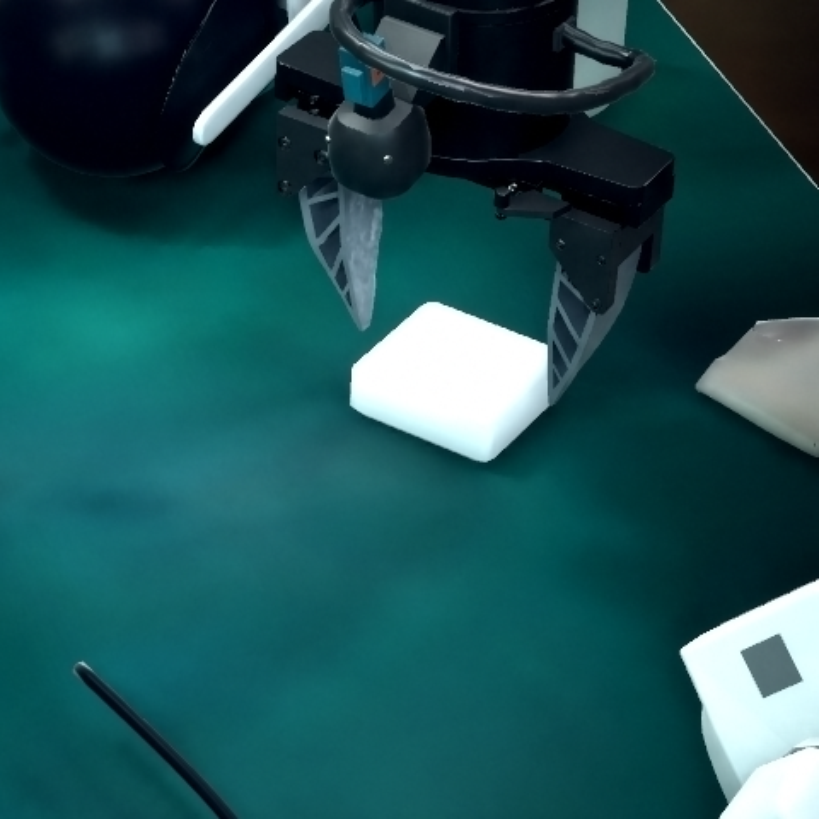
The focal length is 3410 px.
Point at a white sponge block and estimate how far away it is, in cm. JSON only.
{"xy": [413, 374], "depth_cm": 117.6}
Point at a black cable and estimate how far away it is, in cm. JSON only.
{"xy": [169, 758], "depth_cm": 101.3}
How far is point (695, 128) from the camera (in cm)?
135.2
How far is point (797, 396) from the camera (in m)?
1.198
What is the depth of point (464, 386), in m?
1.171
